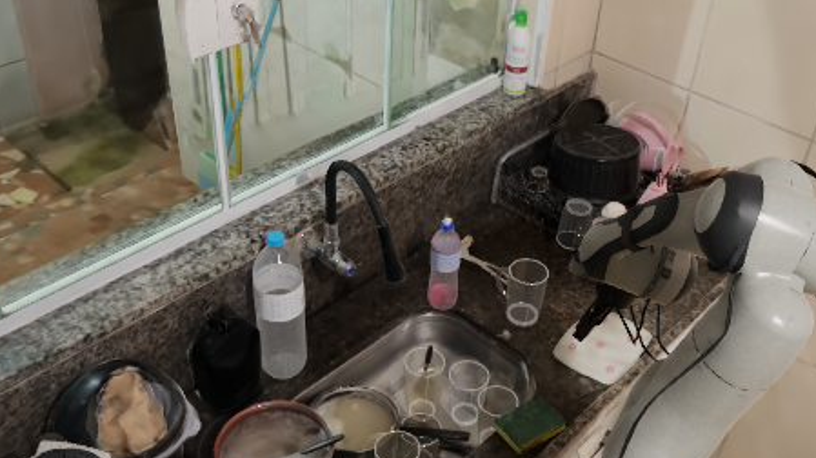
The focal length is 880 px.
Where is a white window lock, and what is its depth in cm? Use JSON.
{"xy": [217, 15], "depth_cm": 139.0}
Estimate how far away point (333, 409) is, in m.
1.71
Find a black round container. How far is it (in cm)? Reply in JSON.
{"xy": [609, 173], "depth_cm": 198.2}
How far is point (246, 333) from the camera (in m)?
1.57
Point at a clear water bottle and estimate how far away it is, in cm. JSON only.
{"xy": [282, 358], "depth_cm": 163.9}
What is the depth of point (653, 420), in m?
1.08
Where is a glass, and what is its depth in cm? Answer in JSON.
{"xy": [462, 411], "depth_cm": 177.4}
